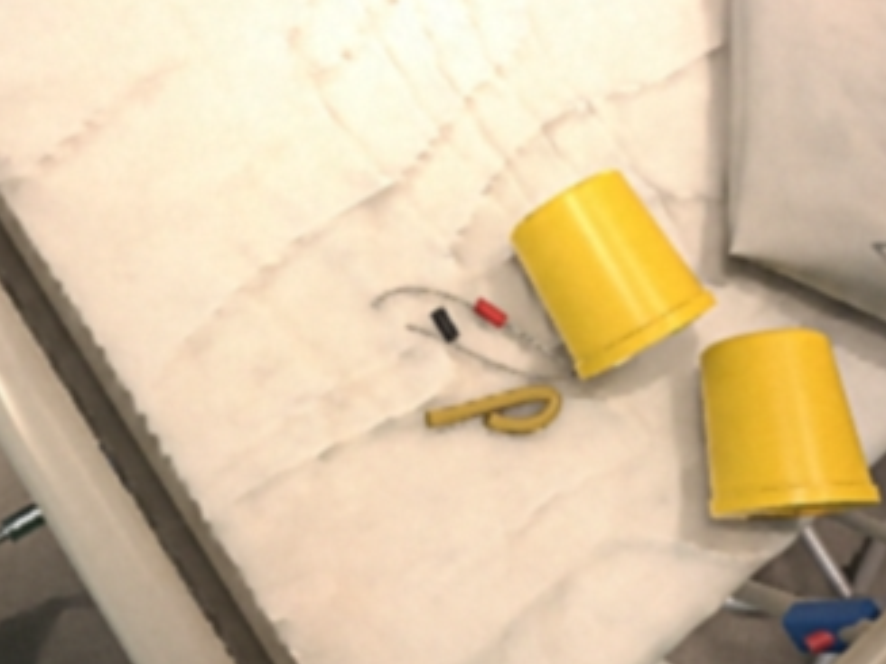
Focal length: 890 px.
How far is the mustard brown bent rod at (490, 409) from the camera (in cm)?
78.2
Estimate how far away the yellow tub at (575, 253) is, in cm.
70.1
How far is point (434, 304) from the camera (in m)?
0.775
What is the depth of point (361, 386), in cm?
74.5
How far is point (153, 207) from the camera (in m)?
0.727
